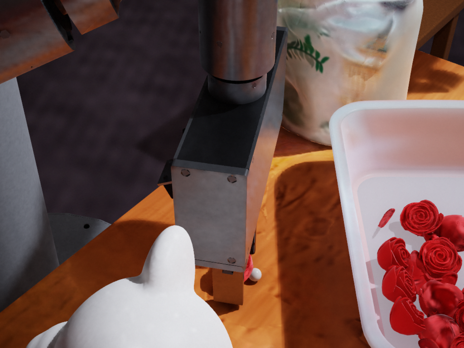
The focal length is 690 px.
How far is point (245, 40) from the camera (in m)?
0.391
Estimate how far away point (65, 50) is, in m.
0.316
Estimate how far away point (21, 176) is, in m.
0.826
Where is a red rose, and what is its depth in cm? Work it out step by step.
Pixel: (424, 219)
Edge pixels: (406, 230), (435, 205)
Span in pixels = sqrt((435 - 406)^2 + (230 - 205)^2) = 38 px
True span: about 3.4 cm
Distance = focal length * true span / span in pixels = 690 * 3.4 / 38 = 61.7 cm
